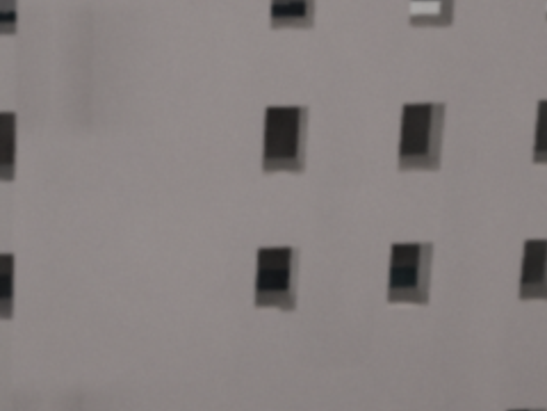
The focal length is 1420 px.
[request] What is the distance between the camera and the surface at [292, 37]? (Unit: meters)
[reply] Estimated at 0.051 meters.
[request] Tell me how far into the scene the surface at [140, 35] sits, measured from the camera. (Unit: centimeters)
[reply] 5.0 centimeters.
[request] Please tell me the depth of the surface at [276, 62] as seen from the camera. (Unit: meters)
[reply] Maybe 0.052 meters.
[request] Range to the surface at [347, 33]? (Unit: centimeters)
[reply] The surface at [347, 33] sits about 5.2 centimeters away.
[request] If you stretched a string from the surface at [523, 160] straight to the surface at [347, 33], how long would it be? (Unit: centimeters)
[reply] roughly 0.8 centimeters
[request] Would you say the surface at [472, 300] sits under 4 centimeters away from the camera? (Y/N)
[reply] N.
